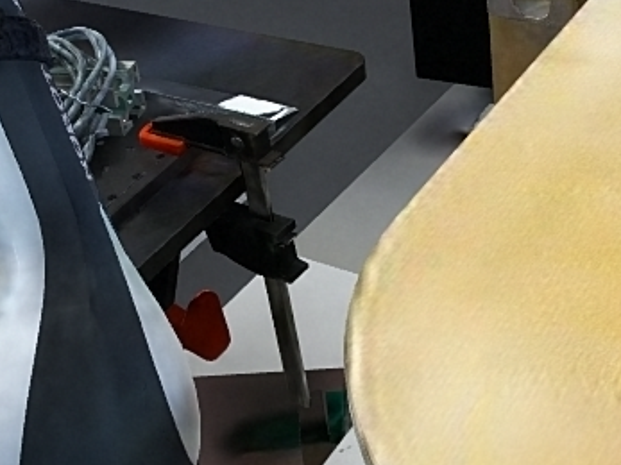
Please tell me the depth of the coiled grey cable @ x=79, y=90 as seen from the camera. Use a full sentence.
Seen from the camera, the coiled grey cable @ x=79, y=90 lies at a depth of 91.0 centimetres.
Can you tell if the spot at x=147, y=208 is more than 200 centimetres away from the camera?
No.
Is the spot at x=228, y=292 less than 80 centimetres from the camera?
No.
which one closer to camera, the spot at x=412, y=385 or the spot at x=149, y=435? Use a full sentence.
Of the spot at x=412, y=385 and the spot at x=149, y=435, the lower depth value goes to the spot at x=412, y=385.
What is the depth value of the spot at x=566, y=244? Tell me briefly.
The depth of the spot at x=566, y=244 is 34.8 centimetres.
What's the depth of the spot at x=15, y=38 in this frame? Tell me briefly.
The depth of the spot at x=15, y=38 is 41.6 centimetres.
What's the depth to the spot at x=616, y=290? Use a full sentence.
The estimated depth of the spot at x=616, y=290 from the camera is 33.1 centimetres.
